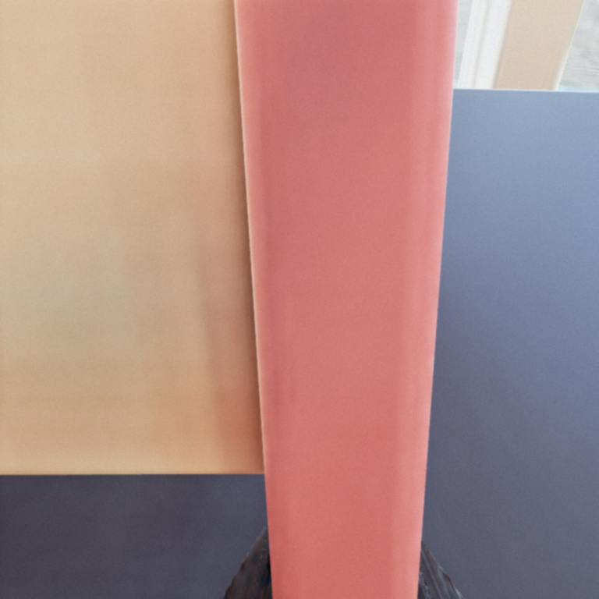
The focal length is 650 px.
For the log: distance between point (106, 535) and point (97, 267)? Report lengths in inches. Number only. 4.9
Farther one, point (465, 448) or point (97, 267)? point (465, 448)
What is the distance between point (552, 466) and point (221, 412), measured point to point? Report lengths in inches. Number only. 5.2
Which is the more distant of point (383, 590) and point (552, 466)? point (552, 466)
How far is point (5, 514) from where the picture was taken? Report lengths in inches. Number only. 6.3
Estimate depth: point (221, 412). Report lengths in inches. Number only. 2.1
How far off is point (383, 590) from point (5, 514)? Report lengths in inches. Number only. 5.4
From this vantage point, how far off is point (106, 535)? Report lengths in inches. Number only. 6.1
